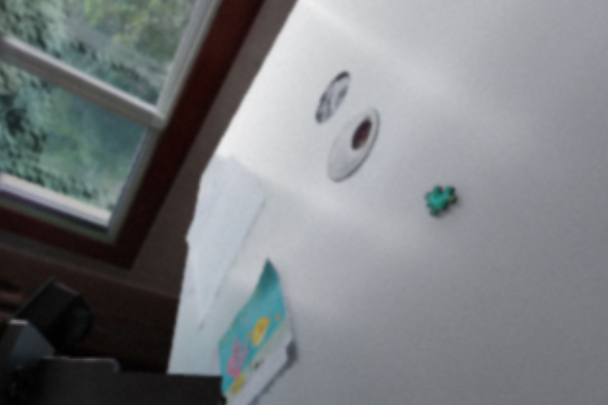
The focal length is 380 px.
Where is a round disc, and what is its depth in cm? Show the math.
Position in the image: (351, 155)
Endpoints: (334, 182), (371, 107)
Span in the image = sqrt((371 - 334)**2 + (182 - 107)**2) = 84 px
Actual span ~ 6.7 cm
Distance = focal length * actual span / span in the image = 380 * 6.7 / 84 = 30.3 cm
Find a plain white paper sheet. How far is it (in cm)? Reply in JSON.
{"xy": [213, 247], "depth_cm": 59.3}
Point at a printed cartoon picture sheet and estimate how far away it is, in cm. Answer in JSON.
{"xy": [248, 373], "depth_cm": 33.2}
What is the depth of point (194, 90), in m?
1.46
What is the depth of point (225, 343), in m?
0.40
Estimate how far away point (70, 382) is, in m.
0.14
